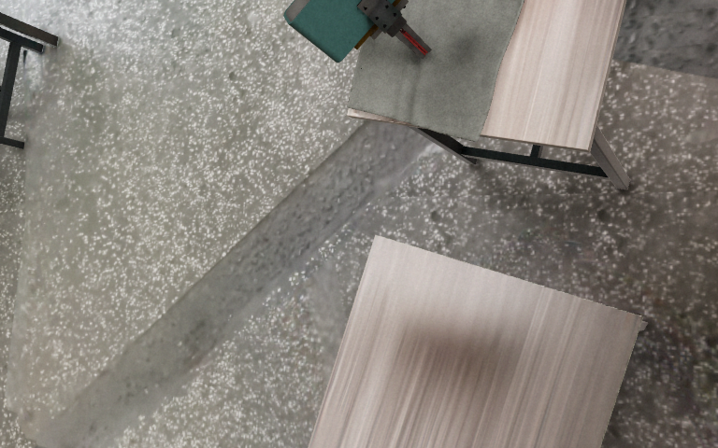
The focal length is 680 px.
Point column 165, row 62 from the light wooden stool at column 570, row 81, distance, in m? 1.17 m
Check which of the table at column 8, row 23 and the light wooden stool at column 570, row 81 is farther from the camera. the table
Tell me how far into the scene point column 373, row 287 sits, measured from the camera. Use m. 0.83 m
